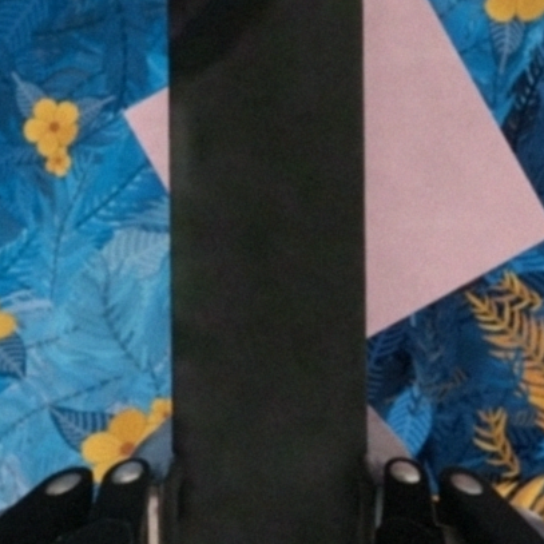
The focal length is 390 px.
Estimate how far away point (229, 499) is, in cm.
9.5
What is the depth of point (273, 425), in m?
0.09
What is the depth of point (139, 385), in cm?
25.0
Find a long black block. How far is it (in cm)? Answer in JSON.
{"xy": [297, 24], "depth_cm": 9.3}
